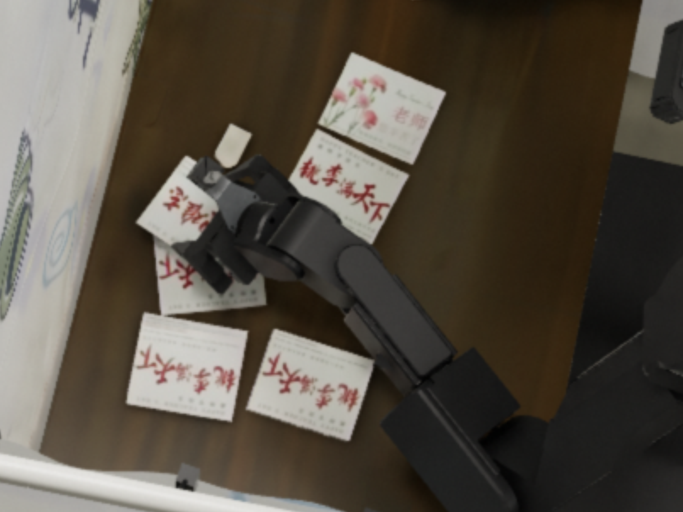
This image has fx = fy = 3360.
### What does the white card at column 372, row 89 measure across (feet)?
About 0.4 feet.

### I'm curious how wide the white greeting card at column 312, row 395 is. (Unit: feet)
About 0.4 feet.

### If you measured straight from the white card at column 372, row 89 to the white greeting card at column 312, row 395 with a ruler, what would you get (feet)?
About 1.1 feet.

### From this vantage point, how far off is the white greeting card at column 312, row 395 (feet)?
About 11.4 feet.

